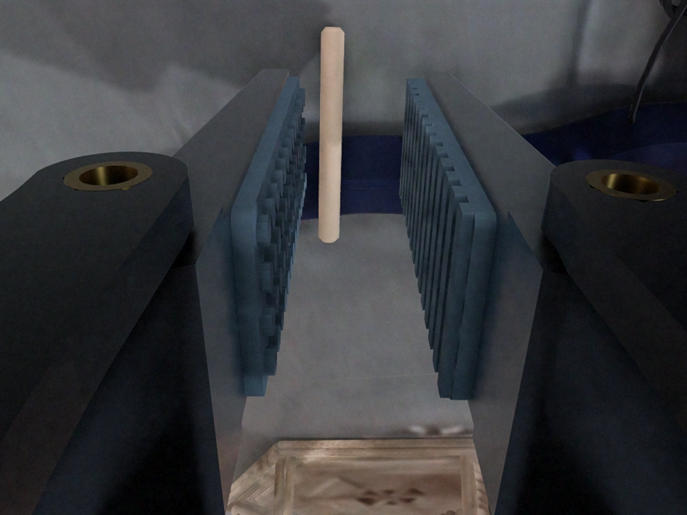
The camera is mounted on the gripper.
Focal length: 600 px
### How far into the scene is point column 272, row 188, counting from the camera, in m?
around 0.063 m

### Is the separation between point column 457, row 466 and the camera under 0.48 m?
yes

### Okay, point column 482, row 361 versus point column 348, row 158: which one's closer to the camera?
point column 482, row 361

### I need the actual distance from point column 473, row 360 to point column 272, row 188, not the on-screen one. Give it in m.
around 0.027 m

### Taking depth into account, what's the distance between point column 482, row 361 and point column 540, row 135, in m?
around 0.091 m

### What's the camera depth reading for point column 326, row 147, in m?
around 0.124 m

